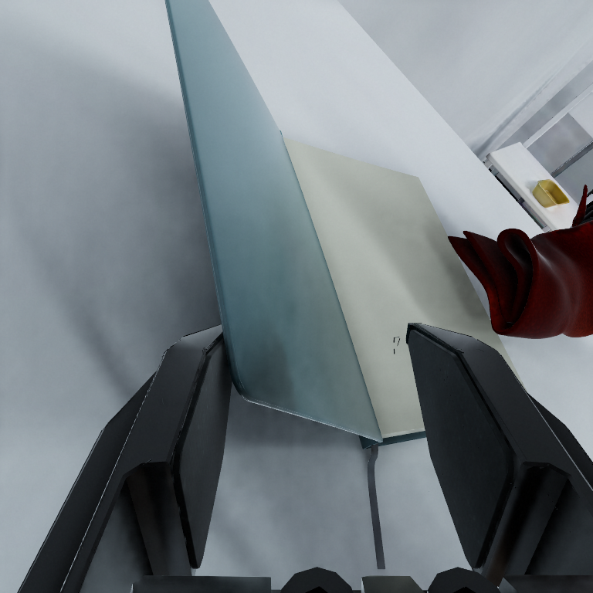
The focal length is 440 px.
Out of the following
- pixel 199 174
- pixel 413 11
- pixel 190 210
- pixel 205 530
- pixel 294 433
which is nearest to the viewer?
pixel 205 530

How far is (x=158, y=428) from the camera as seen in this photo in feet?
0.204

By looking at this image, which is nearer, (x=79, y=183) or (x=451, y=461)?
(x=451, y=461)

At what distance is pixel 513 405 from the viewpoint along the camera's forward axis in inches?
2.60

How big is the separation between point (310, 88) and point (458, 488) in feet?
1.271

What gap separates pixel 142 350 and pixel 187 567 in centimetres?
13.1

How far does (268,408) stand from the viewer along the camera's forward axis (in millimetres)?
204

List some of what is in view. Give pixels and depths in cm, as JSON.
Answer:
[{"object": "teal notebook", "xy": [301, 235], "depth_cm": 21.4}, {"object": "dark red cloth", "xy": [522, 292], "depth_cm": 26.8}, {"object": "yellow container", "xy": [551, 189], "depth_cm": 164.4}]

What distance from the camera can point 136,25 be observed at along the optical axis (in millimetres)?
310

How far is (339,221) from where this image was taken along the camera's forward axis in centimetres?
29.1

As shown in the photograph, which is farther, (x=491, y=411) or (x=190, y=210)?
(x=190, y=210)

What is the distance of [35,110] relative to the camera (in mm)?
226

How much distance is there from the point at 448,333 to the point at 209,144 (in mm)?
84

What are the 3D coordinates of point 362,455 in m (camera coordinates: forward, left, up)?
(0.217, -0.033, -0.079)

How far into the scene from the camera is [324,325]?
183 millimetres

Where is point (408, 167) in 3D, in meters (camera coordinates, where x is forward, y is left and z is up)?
(0.410, -0.105, 0.121)

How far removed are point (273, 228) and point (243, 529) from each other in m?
0.117

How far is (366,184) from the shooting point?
0.334 metres
